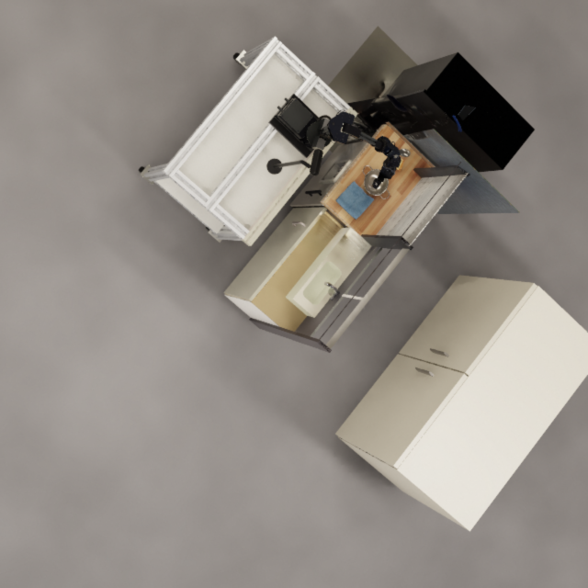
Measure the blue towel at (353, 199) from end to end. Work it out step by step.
Actual size: about 10.8 cm
Edge pixels: (344, 191), (365, 210)
Apparent size = sqrt((365 - 344)^2 + (210 - 191)^2) = 28 px
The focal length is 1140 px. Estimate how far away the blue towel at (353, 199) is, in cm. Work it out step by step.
Depth = focal length * actual size / apparent size = 1140 * 10.8 / 28 = 439.7 cm
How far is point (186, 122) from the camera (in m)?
4.531
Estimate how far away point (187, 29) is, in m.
4.510
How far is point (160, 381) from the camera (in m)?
4.565
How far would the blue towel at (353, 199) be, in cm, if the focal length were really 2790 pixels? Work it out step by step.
Depth = focal length * actual size / apparent size = 2790 * 10.8 / 28 = 1076.1 cm
